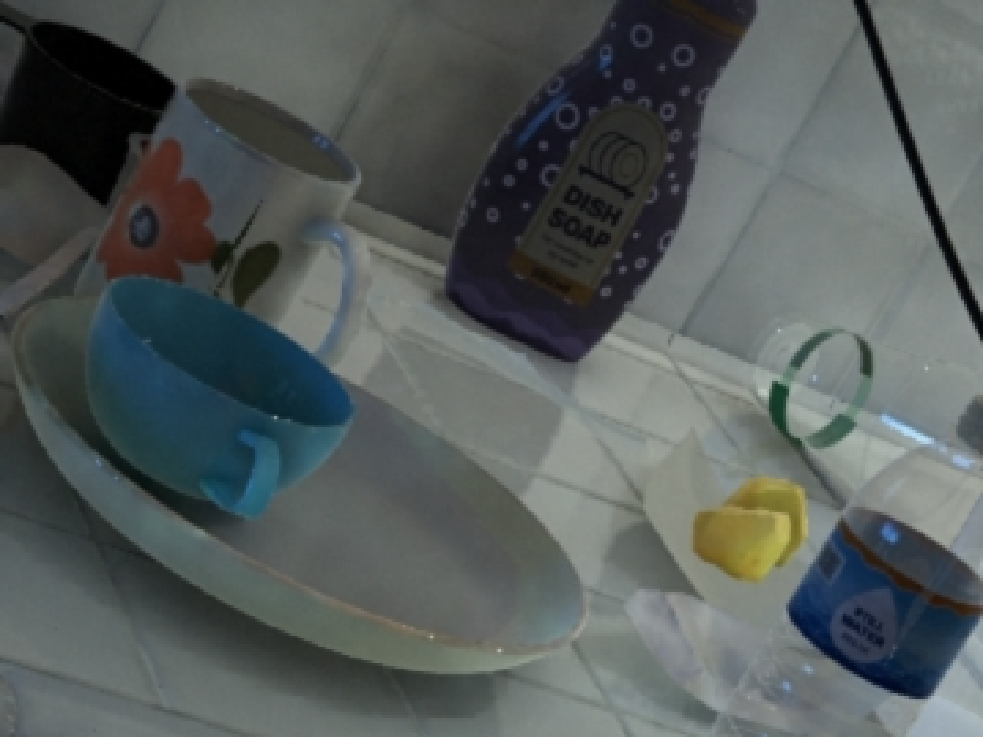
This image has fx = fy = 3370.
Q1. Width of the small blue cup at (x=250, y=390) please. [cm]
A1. 9 cm

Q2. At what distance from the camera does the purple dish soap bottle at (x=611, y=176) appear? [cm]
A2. 165 cm

